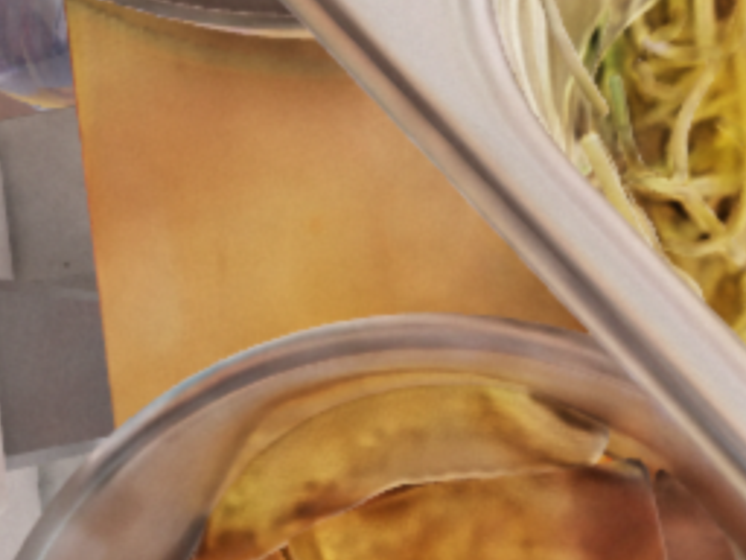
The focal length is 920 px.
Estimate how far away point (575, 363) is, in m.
0.166
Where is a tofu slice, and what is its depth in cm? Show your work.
Pixel: (543, 436)
Edge pixels: (207, 517), (559, 404)
Size in the image = √((559 − 207)² + (517 − 404)²) = 370 px
Actual size ≈ 9.9 cm
Depth = focal length × actual size / size in the image = 920 × 9.9 / 370 = 24.6 cm
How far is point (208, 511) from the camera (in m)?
0.253
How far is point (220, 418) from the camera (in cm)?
19.7
